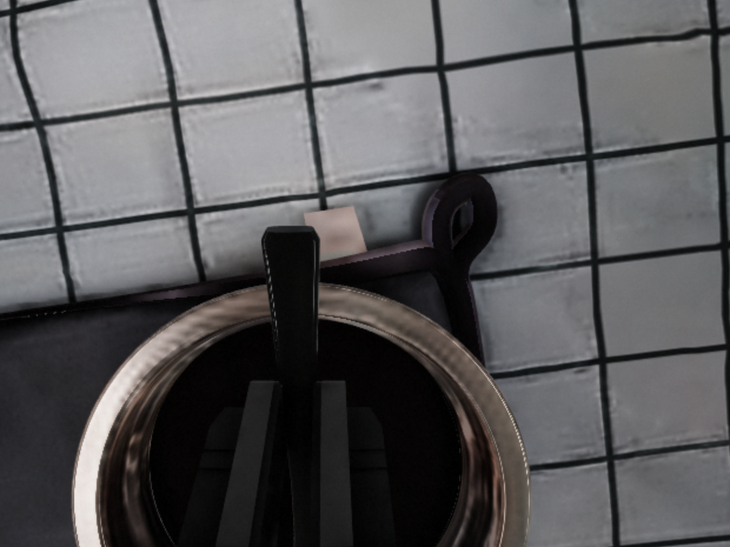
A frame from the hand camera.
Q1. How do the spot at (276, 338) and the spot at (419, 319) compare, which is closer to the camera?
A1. the spot at (276, 338)

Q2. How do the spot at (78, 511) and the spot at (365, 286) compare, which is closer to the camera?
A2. the spot at (78, 511)

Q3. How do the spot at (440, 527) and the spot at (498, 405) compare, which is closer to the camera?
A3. the spot at (498, 405)

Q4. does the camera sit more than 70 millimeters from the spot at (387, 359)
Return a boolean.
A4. true

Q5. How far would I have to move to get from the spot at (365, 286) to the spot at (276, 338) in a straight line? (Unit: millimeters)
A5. 85 millimeters

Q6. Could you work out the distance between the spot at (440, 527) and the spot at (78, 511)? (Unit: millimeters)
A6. 116 millimeters

